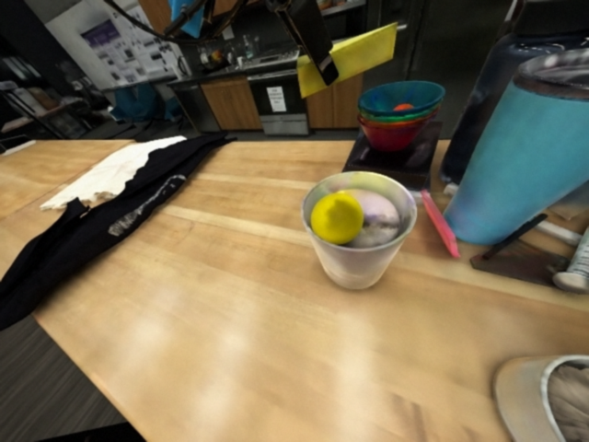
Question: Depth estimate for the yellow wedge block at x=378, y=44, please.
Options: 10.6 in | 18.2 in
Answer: 10.6 in

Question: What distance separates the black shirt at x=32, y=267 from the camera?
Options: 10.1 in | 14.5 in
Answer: 14.5 in

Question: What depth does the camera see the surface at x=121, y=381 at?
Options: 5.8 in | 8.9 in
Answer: 8.9 in

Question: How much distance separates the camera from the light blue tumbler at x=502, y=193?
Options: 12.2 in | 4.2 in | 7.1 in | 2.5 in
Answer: 7.1 in

